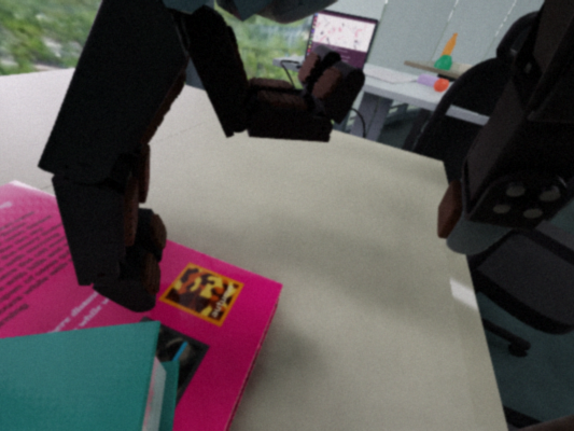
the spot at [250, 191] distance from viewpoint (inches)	11
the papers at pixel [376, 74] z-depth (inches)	45
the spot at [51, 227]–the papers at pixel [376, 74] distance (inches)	52
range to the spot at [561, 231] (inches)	22
